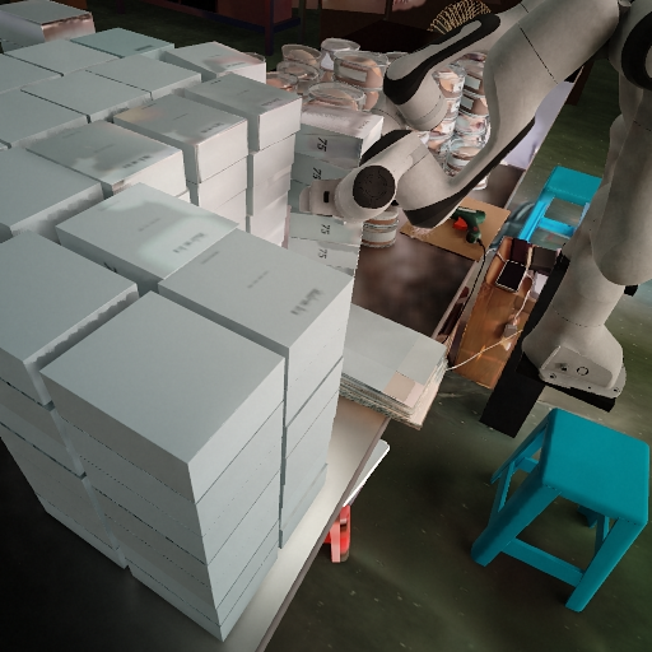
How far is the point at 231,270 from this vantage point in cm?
57.6

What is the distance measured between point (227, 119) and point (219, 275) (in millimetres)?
423

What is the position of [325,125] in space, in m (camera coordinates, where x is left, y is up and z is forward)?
(0.001, 0.410, 1.047)

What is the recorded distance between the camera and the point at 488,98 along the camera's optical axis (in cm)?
78.9

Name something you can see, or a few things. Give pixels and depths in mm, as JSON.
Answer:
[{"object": "stool", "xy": [620, 476], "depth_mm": 1303}, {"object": "green hot glue gun", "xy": [467, 223], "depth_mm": 1508}, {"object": "pale blue-grey box", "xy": [301, 507], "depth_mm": 811}]

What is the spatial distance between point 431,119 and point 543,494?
96.7 cm

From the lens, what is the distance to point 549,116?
2287 mm

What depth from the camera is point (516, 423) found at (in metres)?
1.88

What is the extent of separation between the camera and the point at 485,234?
4.993 feet

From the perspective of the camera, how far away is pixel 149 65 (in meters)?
1.02

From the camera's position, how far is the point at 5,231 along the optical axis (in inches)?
24.04

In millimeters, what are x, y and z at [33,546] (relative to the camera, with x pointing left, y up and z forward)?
(449, -340, 786)

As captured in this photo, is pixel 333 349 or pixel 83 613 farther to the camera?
pixel 83 613

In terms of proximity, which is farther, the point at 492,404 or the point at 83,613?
the point at 492,404

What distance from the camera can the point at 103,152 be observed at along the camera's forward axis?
741mm

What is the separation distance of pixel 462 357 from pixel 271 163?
1344 mm

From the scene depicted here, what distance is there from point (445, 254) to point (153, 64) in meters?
0.86

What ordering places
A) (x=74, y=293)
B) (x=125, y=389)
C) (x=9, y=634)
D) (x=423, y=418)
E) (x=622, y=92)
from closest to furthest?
(x=125, y=389), (x=74, y=293), (x=9, y=634), (x=423, y=418), (x=622, y=92)
